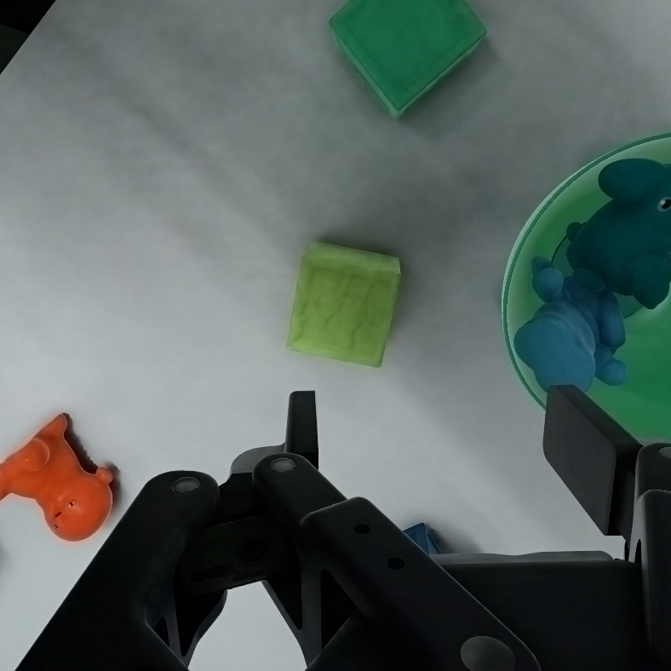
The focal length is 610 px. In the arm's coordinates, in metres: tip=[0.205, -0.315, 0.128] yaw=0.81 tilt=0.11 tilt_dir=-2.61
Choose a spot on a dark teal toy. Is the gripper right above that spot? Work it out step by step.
Dark teal toy: pixel (652, 248)
Spot straight below the gripper: (397, 270)
Gap right in the image ≈ 0.122 m
Gap up in the image ≈ 0.021 m
Image right, in the arm's axes = (cos(yaw), sin(yaw)) = (cos(0.81), sin(0.81)) = (0.689, 0.724)
Image up, in the arm's axes = (-sin(yaw), cos(yaw)) = (-0.724, 0.689)
Move = gap right × image right + gap up × image up = 0.122 × (0.689, 0.724) + 0.021 × (-0.724, 0.689) = (0.069, 0.103) m
New position = tip + move = (0.205, -0.315) + (0.069, 0.103) = (0.274, -0.212) m
Distance to move = √(0.069² + 0.103²) = 0.124 m
Lined up (within 0.02 m)? 0.124 ≥ 0.02, so no
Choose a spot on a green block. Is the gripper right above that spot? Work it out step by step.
Green block: pixel (422, 53)
Spot straight below the gripper: (397, 270)
Gap right in the image ≈ 0.009 m
Gap up in the image ≈ 0.116 m
Image right, in the arm's axes = (cos(yaw), sin(yaw)) = (cos(0.81), sin(0.81)) = (0.689, 0.724)
Image up, in the arm's axes = (-sin(yaw), cos(yaw)) = (-0.724, 0.689)
Move = gap right × image right + gap up × image up = 0.009 × (0.689, 0.724) + 0.116 × (-0.724, 0.689) = (-0.078, 0.086) m
New position = tip + move = (0.205, -0.315) + (-0.078, 0.086) = (0.127, -0.229) m
Distance to move = √((-0.078)² + 0.086²) = 0.116 m
Lined up (within 0.02 m)? 0.116 ≥ 0.02, so no
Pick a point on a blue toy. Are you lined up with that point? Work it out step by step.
Blue toy: pixel (584, 349)
Spot straight below the gripper: (397, 270)
Gap right in the image ≈ 0.087 m
Gap up in the image ≈ -0.025 m
Image right, in the arm's axes = (cos(yaw), sin(yaw)) = (cos(0.81), sin(0.81)) = (0.689, 0.724)
Image up, in the arm's axes = (-sin(yaw), cos(yaw)) = (-0.724, 0.689)
Move = gap right × image right + gap up × image up = 0.087 × (0.689, 0.724) + (-0.025) × (-0.724, 0.689) = (0.078, 0.046) m
New position = tip + move = (0.205, -0.315) + (0.078, 0.046) = (0.283, -0.269) m
Distance to move = √(0.078² + 0.046²) = 0.091 m
Lined up (within 0.02 m)? 0.091 ≥ 0.02, so no
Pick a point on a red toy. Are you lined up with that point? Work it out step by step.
Red toy: pixel (57, 491)
Spot straight below the gripper: (397, 270)
Gap right in the image ≈ -0.227 m
Gap up in the image ≈ -0.143 m
Image right, in the arm's axes = (cos(yaw), sin(yaw)) = (cos(0.81), sin(0.81)) = (0.689, 0.724)
Image up, in the arm's axes = (-sin(yaw), cos(yaw)) = (-0.724, 0.689)
Move = gap right × image right + gap up × image up = -0.227 × (0.689, 0.724) + (-0.143) × (-0.724, 0.689) = (-0.053, -0.263) m
New position = tip + move = (0.205, -0.315) + (-0.053, -0.263) = (0.152, -0.578) m
Distance to move = √((-0.053)² + (-0.263)²) = 0.268 m
Lined up (within 0.02 m)? 0.268 ≥ 0.02, so no
